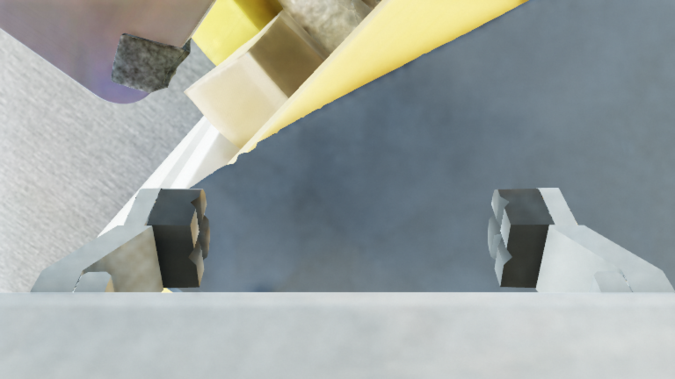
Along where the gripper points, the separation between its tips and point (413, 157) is 15.5 centimeters.
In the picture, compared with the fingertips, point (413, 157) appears higher.
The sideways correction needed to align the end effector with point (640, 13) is 13.0 centimeters to the right.
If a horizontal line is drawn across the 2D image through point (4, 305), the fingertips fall above it.
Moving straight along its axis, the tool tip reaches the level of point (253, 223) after 15.0 centimeters.
